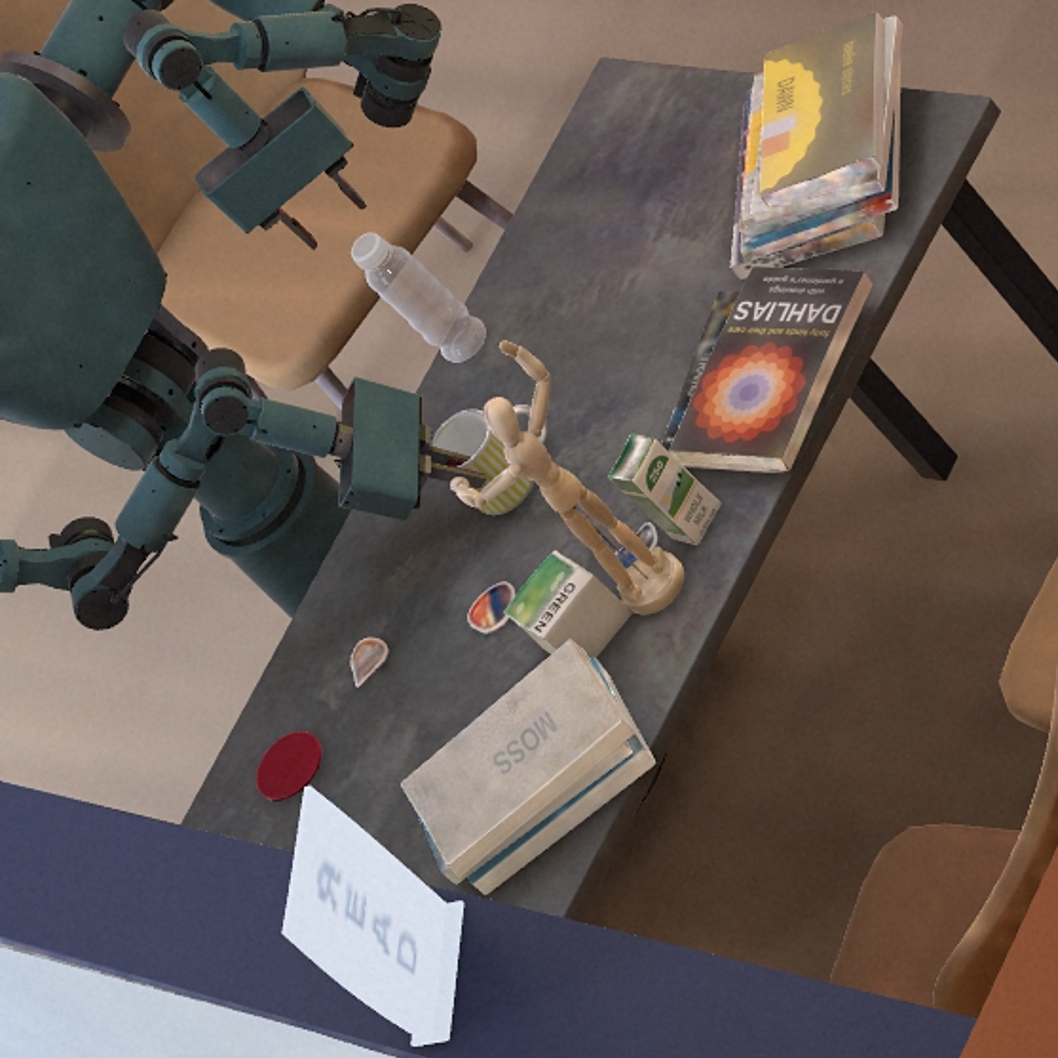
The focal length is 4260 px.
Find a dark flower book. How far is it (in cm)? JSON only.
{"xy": [743, 409], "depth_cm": 445.2}
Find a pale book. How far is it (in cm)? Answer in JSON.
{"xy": [555, 737], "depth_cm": 429.5}
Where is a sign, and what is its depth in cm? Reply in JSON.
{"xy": [333, 899], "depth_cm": 357.9}
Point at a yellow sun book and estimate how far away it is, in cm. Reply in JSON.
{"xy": [821, 109], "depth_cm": 454.5}
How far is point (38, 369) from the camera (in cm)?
462.2
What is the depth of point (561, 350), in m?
4.736
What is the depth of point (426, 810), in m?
4.341
